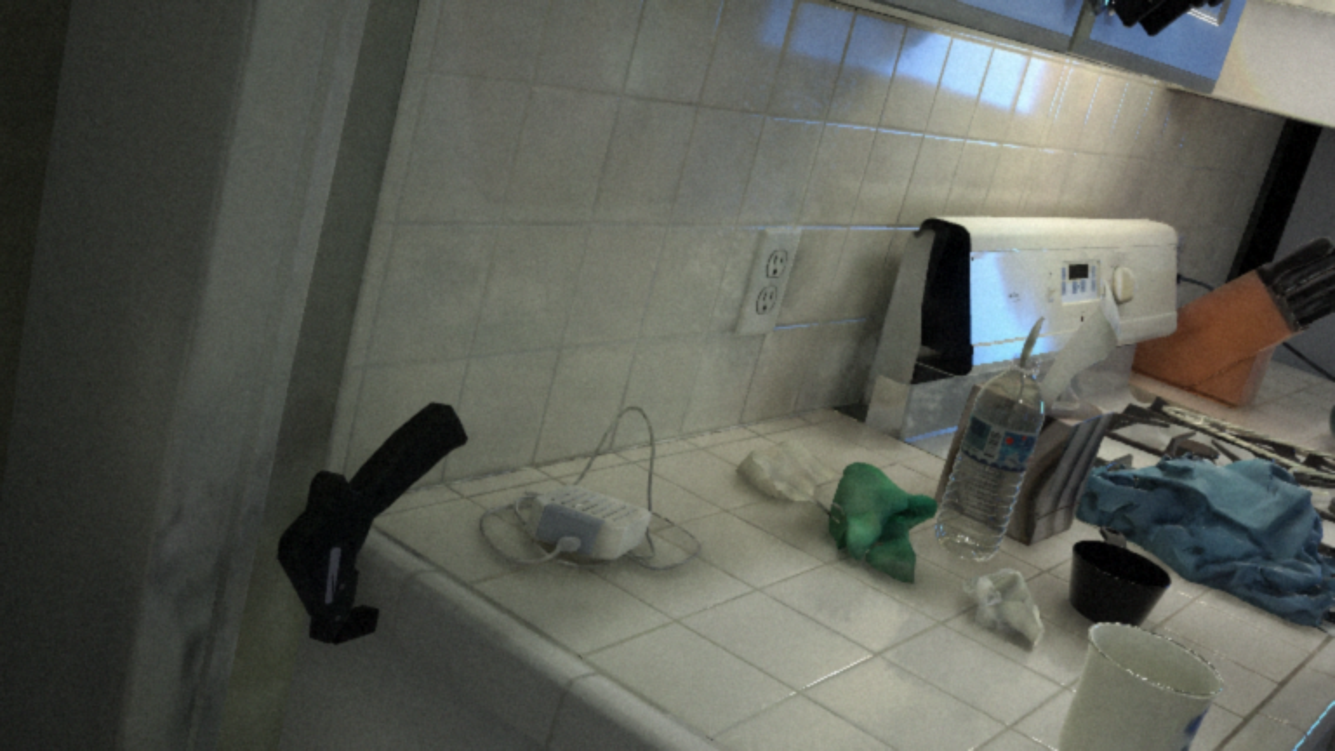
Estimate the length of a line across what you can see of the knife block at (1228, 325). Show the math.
Physical size ~ 20.8 cm
Endpoints: (1182, 390), (1261, 282)
Size in pixels = sqrt((1261 - 1182)**2 + (390 - 282)**2) = 134 px
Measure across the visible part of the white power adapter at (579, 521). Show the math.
Physical size ~ 9.4 cm
Endpoints: (532, 505), (641, 542)
Size in pixels = sqrt((641 - 532)**2 + (542 - 505)**2) = 115 px
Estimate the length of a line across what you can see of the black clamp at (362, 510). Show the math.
Physical size ~ 15.2 cm
Endpoints: (309, 622), (406, 420)
Size in pixels = sqrt((406 - 309)**2 + (622 - 420)**2) = 224 px
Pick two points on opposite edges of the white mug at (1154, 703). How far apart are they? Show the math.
Physical size ~ 7.9 cm
Endpoints: (1078, 682), (1203, 717)
Size in pixels = sqrt((1203 - 1078)**2 + (717 - 682)**2) = 130 px
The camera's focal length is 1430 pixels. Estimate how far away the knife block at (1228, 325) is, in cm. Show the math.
Distance from the camera = focal length * physical size / size in pixels = 1430 * 20.8 / 134 = 222.0 cm
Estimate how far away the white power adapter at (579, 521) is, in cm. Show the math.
Distance from the camera = focal length * physical size / size in pixels = 1430 * 9.4 / 115 = 116.9 cm
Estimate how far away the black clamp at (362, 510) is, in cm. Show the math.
Distance from the camera = focal length * physical size / size in pixels = 1430 * 15.2 / 224 = 97.0 cm
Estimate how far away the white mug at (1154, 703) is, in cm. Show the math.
Distance from the camera = focal length * physical size / size in pixels = 1430 * 7.9 / 130 = 86.9 cm
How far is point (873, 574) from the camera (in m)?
1.224
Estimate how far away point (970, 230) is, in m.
1.583
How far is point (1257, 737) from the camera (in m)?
1.103
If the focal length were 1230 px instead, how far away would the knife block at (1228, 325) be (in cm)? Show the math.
Distance from the camera = focal length * physical size / size in pixels = 1230 * 20.8 / 134 = 190.9 cm
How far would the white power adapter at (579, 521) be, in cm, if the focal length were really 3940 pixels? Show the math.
Distance from the camera = focal length * physical size / size in pixels = 3940 * 9.4 / 115 = 322.1 cm
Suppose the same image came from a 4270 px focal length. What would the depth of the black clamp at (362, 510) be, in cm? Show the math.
Distance from the camera = focal length * physical size / size in pixels = 4270 * 15.2 / 224 = 289.8 cm
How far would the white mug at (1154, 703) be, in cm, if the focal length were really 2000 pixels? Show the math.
Distance from the camera = focal length * physical size / size in pixels = 2000 * 7.9 / 130 = 121.5 cm
